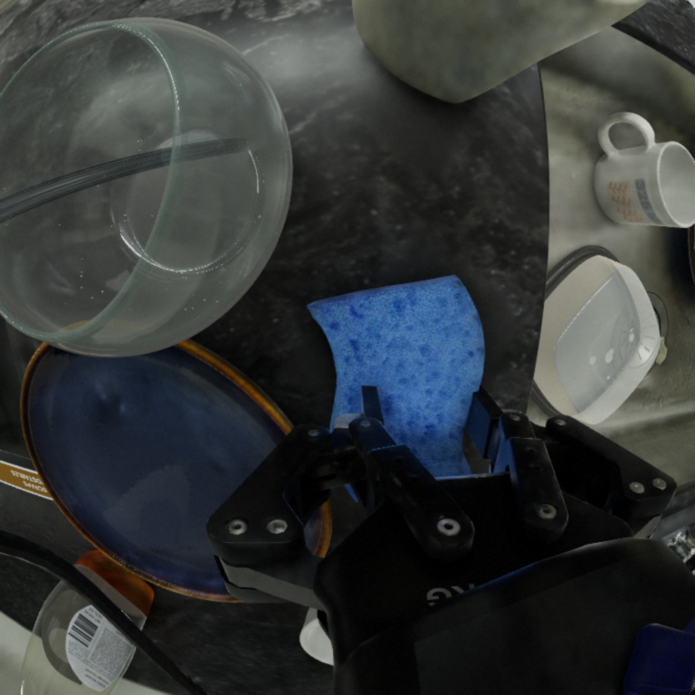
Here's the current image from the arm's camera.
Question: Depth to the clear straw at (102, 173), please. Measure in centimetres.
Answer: The clear straw at (102, 173) has a depth from the camera of 8.8 cm.

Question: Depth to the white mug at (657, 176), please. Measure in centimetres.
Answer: The white mug at (657, 176) has a depth from the camera of 18.3 cm.

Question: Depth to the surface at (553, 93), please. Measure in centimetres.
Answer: The surface at (553, 93) has a depth from the camera of 23.8 cm.

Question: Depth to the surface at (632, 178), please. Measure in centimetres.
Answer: The surface at (632, 178) has a depth from the camera of 21.5 cm.

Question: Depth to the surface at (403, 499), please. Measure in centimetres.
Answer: The surface at (403, 499) has a depth from the camera of 7.6 cm.

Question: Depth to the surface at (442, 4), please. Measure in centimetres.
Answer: The surface at (442, 4) has a depth from the camera of 5.6 cm.

